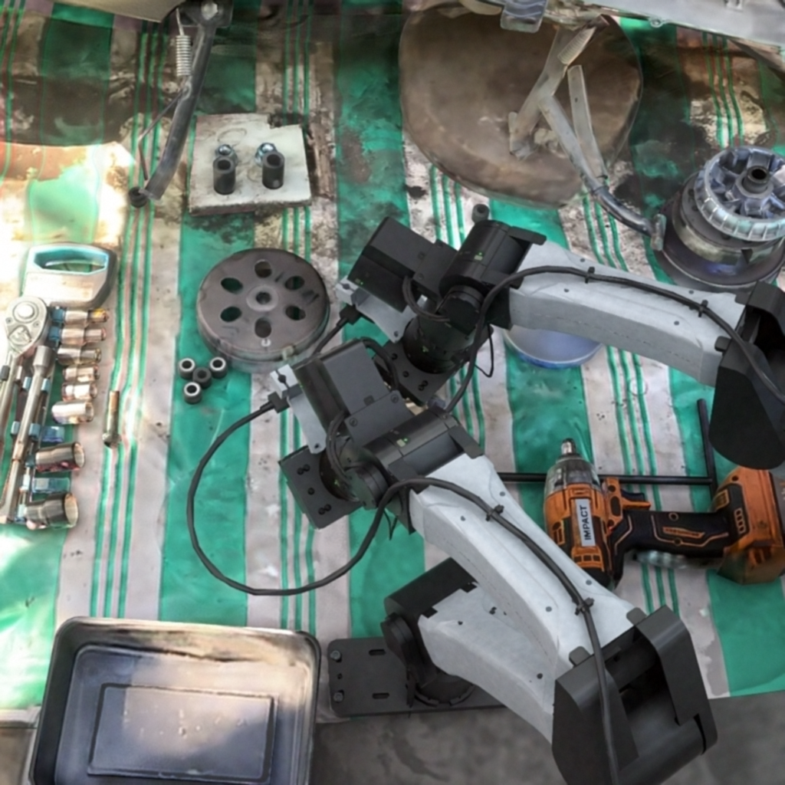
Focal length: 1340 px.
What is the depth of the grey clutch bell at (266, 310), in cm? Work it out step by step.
True size ~ 13.6 cm
Opposite edges: (196, 310), (330, 310)
Size in pixels = 330 - 196 = 134 px
Distance from the camera = focal length * true size / size in pixels = 1340 * 13.6 / 134 = 136.0 cm
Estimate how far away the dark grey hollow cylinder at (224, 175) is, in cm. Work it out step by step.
True size ~ 4.3 cm
Opposite edges: (223, 156), (225, 195)
Size in pixels = sqrt((225 - 223)**2 + (195 - 156)**2) = 39 px
Distance from the camera = focal length * true size / size in pixels = 1340 * 4.3 / 39 = 147.7 cm
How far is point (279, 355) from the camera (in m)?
1.34
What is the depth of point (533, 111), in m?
1.45
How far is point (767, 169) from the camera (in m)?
1.41
